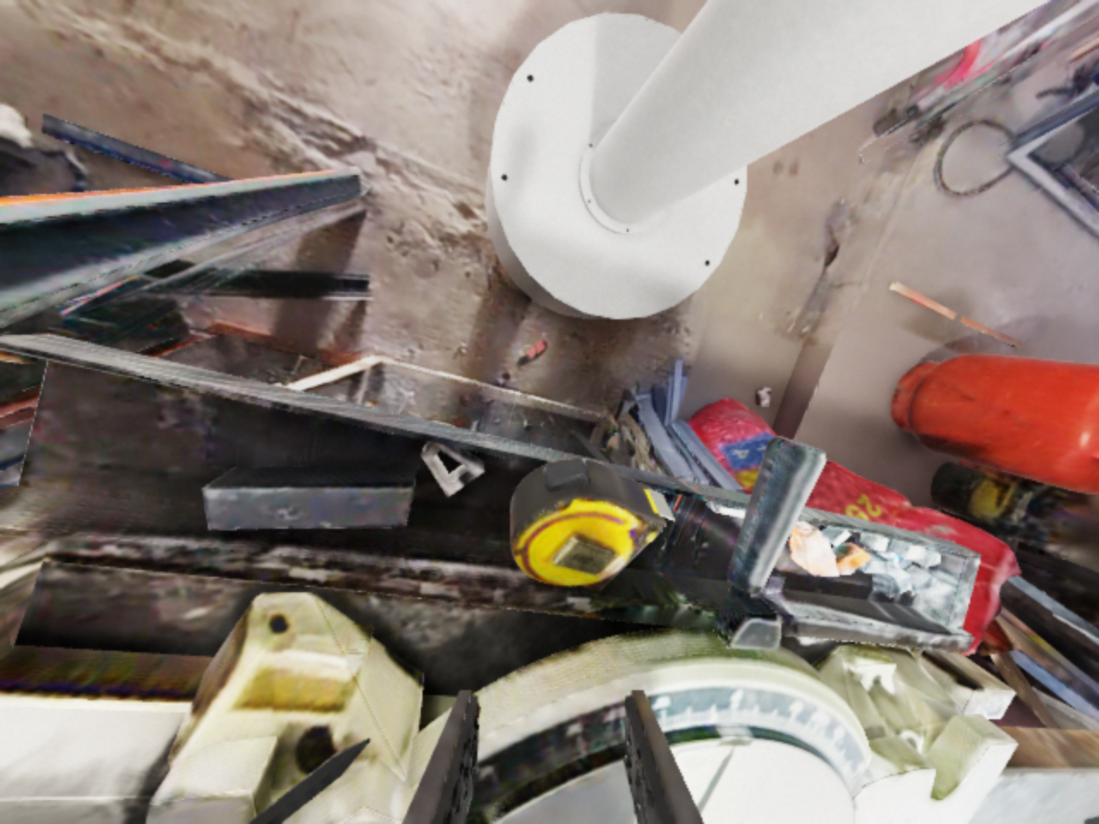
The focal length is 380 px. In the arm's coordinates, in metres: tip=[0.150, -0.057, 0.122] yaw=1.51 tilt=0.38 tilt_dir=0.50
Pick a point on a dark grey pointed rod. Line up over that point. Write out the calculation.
Dark grey pointed rod: pixel (291, 807)
Where the gripper would land: (516, 558)
Offset right in the picture: about -0.089 m
Offset up in the picture: about -0.046 m
Picture right, in the arm's axes = (cos(yaw), sin(yaw)) = (cos(1.51), sin(1.51)) = (0.061, 0.998)
Picture up, in the arm's axes = (-sin(yaw), cos(yaw)) = (-0.998, 0.061)
Move = offset right * picture right + offset up * picture up = -0.089 * (0.061, 0.998) + (-0.046) * (-0.998, 0.061) = (0.040, -0.092) m
Target = tip + move = (0.150, -0.057) + (0.040, -0.092) = (0.190, -0.149) m
Distance to move = sqrt(0.040^2 + (-0.092)^2) = 0.100 m
Already lined up (within 0.02 m)? 0.100 >= 0.02, so no
